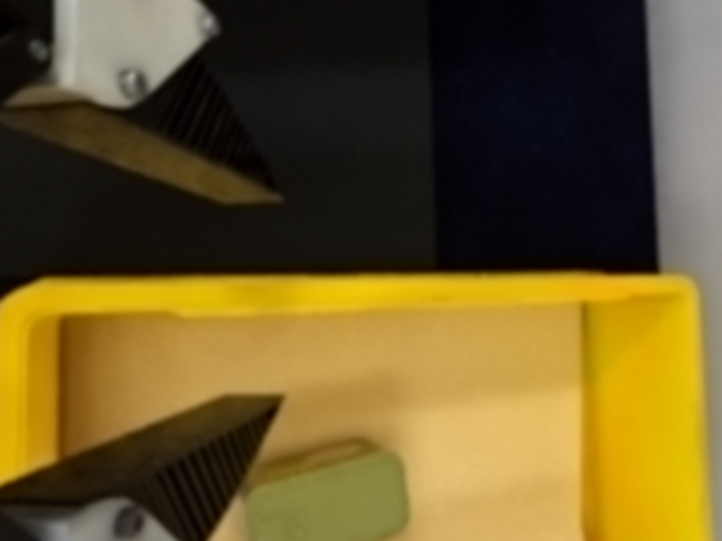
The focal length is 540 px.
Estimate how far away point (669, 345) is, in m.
0.433
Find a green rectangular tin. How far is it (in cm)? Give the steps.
Pixel: (362, 484)
Edges: (238, 529), (407, 484)
Size in the image = √((407 - 238)² + (529 - 484)²) = 175 px
Actual size ≈ 11.0 cm
Distance = focal length · actual size / size in the image = 540 · 11.0 / 175 = 33.9 cm
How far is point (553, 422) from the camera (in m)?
0.485
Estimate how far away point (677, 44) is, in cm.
60.2
